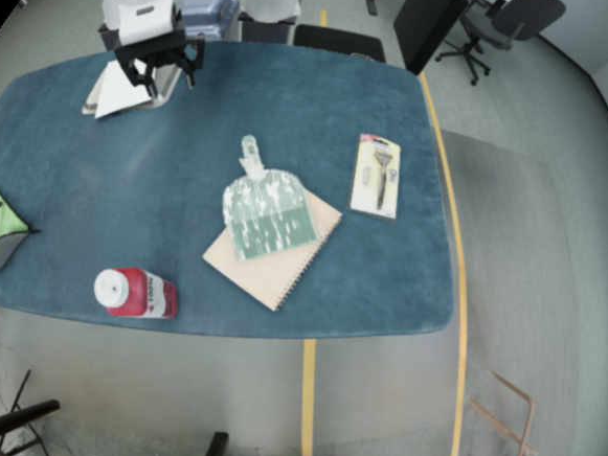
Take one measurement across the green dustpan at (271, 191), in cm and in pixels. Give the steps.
Real size ≈ 13.7 cm
Endpoints: (222, 204), (302, 184)
Size in pixels = √((302 - 222)² + (204 - 184)²) = 82 px
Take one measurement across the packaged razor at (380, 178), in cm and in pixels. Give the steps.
Real size ≈ 10.0 cm
Endpoints: (351, 173), (398, 181)
Size in pixels = √((398 - 351)² + (181 - 173)²) = 48 px
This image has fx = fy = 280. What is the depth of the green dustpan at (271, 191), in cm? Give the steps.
Depth = focal length · real size / size in pixels = 280 · 13.7 / 82 = 46.8 cm
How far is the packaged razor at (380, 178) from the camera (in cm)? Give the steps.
Depth = focal length · real size / size in pixels = 280 · 10.0 / 48 = 58.3 cm
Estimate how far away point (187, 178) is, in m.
0.461
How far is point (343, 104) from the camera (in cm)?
59.3
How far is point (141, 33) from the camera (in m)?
0.186
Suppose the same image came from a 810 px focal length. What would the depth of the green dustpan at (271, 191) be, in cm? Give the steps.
Depth = focal length · real size / size in pixels = 810 · 13.7 / 82 = 135.3 cm
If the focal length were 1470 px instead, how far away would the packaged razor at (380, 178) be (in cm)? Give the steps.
Depth = focal length · real size / size in pixels = 1470 · 10.0 / 48 = 306.2 cm
